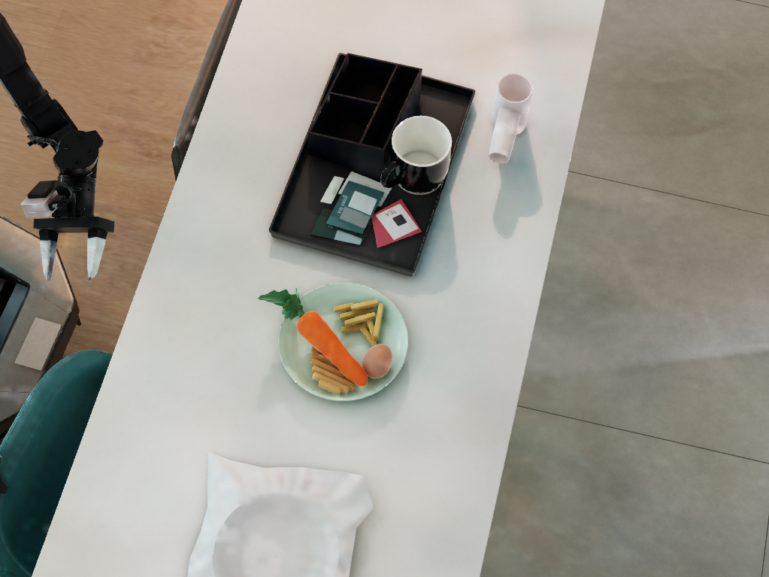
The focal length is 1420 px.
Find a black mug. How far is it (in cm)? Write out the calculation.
Location: (422, 168)
Edge pixels: (409, 192), (430, 117)
Span in pixels = sqrt((430 - 409)^2 + (192 - 117)^2) = 78 px
Real span ≈ 12.4 cm
Distance from the camera = focal length * real span / span in pixels = 1420 * 12.4 / 78 = 225.7 cm
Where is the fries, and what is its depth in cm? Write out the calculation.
Location: (373, 337)
Edge pixels: (339, 316), (380, 323)
Span in pixels = sqrt((380 - 339)^2 + (323 - 316)^2) = 42 px
Real span ≈ 6.6 cm
Distance from the camera = focal length * real span / span in pixels = 1420 * 6.6 / 42 = 223.1 cm
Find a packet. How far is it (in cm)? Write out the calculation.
Location: (357, 211)
Edge pixels: (338, 199), (371, 216)
Span in pixels = sqrt((371 - 338)^2 + (216 - 199)^2) = 37 px
Real span ≈ 6.0 cm
Distance from the camera = focal length * real span / span in pixels = 1420 * 6.0 / 37 = 230.3 cm
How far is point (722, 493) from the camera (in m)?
2.984
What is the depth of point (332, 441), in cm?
208.1
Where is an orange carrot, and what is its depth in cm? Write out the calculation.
Location: (312, 331)
Edge pixels: (274, 290), (365, 372)
Span in pixels = sqrt((365 - 274)^2 + (372 - 290)^2) = 122 px
Real span ≈ 18.0 cm
Distance from the camera = focal length * real span / span in pixels = 1420 * 18.0 / 122 = 209.5 cm
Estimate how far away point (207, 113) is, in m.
2.321
